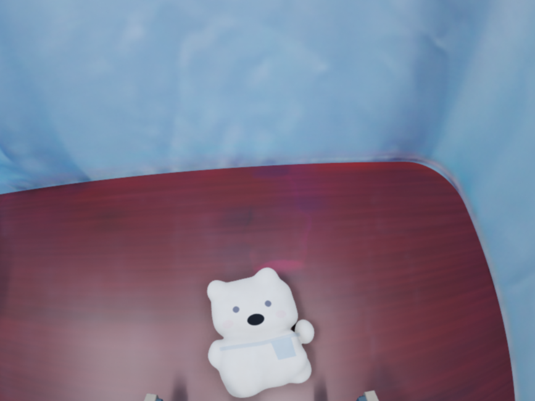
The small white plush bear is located 37 mm from the end effector's fingertips.
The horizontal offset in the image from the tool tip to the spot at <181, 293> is 50 mm to the left.
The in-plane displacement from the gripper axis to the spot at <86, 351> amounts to 116 mm to the left and 38 mm down.
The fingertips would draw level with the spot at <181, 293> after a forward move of 79 mm.
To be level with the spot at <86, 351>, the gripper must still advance 40 mm.
